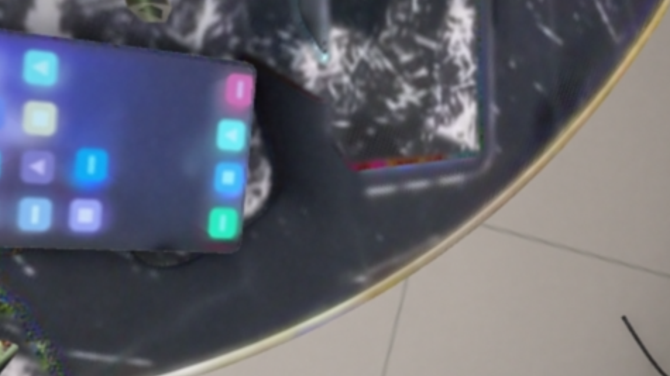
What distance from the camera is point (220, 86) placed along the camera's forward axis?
34.3 cm

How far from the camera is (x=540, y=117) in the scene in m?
0.434

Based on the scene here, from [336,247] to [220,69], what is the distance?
8.6 centimetres

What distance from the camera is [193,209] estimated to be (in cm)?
34.1

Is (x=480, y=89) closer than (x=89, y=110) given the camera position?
No

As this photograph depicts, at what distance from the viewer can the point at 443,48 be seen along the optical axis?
0.404m

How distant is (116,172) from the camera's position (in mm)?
326

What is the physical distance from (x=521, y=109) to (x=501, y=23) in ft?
0.122

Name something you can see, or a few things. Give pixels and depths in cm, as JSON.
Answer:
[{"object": "phone", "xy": [122, 134], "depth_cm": 32.6}]

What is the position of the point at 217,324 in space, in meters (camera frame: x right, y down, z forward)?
(-0.042, 0.050, 0.362)

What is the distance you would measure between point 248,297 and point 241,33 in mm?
96

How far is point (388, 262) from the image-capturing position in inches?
15.72

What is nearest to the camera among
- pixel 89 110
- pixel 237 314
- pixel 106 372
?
pixel 89 110

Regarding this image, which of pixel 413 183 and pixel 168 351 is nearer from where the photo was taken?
pixel 168 351

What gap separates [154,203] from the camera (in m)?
0.334

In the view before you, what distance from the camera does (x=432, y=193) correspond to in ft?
1.337

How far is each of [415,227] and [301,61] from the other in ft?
0.275

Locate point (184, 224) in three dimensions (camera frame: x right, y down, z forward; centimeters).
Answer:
(-5.1, 1.2, 34.0)
